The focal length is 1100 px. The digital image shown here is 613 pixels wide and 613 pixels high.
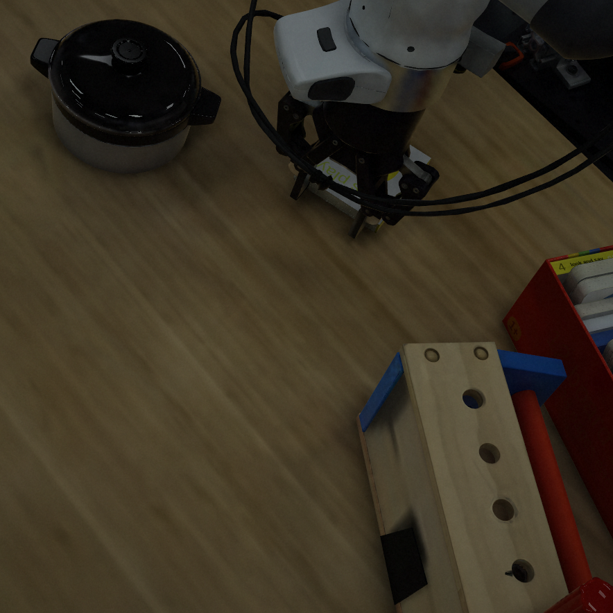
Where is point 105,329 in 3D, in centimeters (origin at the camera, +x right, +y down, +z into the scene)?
(-15.6, 1.8, 85.2)

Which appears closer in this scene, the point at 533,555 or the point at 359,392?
the point at 533,555

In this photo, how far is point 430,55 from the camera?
0.744m

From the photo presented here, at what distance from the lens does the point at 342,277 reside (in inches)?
36.68

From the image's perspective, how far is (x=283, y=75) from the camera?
770 mm

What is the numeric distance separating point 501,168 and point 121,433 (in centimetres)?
45.3

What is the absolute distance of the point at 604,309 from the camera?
859 millimetres

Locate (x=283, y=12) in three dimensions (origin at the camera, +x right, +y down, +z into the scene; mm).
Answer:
(-22, -290, 1083)

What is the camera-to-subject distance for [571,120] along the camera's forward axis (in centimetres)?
128.4

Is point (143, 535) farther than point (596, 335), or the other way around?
point (596, 335)

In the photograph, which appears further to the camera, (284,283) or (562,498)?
(284,283)

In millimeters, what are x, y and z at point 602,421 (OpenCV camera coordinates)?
(225, 88, 843)

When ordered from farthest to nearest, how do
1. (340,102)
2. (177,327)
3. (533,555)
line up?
(177,327) → (340,102) → (533,555)

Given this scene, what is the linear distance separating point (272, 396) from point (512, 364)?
7.38 inches

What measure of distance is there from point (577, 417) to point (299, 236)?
0.273m

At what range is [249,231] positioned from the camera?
93.4cm

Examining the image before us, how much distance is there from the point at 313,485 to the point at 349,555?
0.058m

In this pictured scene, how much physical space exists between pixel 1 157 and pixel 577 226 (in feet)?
1.706

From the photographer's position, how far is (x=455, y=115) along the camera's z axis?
1064 mm

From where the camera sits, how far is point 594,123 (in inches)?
50.76

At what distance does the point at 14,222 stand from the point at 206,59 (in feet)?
0.848

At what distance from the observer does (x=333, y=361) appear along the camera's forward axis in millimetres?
885

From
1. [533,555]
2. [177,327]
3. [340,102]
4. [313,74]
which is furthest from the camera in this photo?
[177,327]
